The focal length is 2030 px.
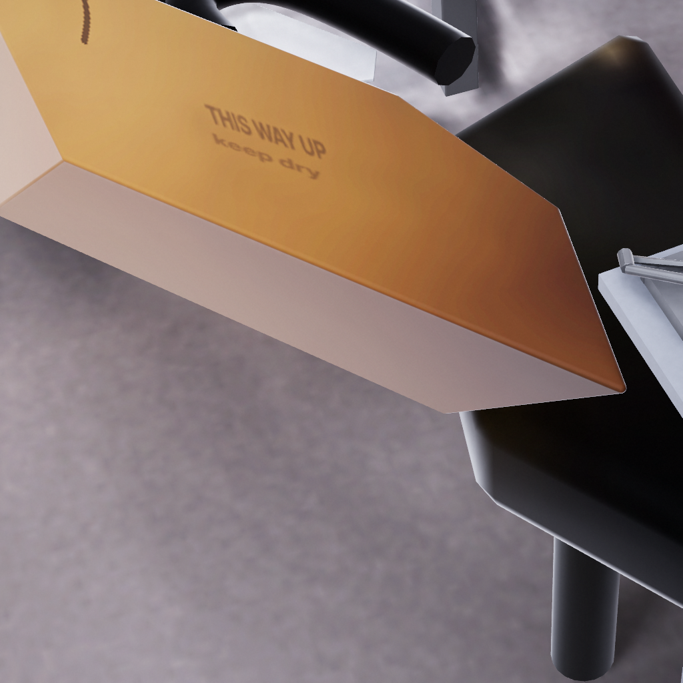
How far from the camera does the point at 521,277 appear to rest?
1189mm

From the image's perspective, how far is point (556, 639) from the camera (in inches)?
69.07

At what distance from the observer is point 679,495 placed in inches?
52.48

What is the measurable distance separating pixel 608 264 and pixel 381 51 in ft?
0.735

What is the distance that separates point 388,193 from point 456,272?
0.080 m

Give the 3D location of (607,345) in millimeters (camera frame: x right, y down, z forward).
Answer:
(151, 2, 1149)

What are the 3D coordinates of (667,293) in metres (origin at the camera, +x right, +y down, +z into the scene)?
(0.169, -0.025, 1.051)

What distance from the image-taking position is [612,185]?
4.957 feet

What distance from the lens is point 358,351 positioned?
132.3 cm

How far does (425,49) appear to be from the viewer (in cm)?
140.2

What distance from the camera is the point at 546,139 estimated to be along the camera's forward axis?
5.074 ft

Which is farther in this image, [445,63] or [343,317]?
[445,63]

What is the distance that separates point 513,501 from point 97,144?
15.34 inches

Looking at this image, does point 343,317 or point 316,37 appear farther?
point 316,37

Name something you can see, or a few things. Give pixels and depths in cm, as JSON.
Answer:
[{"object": "brown carton", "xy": [224, 153], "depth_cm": 127.7}]

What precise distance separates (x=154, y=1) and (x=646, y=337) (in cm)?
49.7

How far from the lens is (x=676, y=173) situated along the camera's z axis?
151.5 cm

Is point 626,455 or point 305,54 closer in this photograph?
point 626,455
